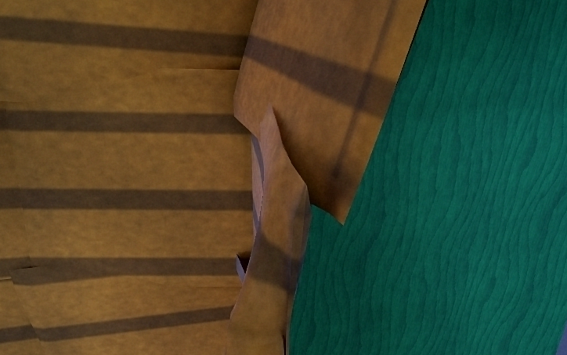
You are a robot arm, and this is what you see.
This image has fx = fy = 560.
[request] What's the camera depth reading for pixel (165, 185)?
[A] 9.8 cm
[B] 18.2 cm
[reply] B
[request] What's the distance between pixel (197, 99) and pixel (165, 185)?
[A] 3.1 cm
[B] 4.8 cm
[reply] A
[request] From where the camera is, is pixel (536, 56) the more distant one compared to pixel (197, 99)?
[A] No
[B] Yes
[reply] B
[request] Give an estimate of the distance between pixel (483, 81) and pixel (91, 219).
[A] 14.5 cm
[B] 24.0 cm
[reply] A
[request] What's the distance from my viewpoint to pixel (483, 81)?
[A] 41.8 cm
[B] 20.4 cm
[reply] B
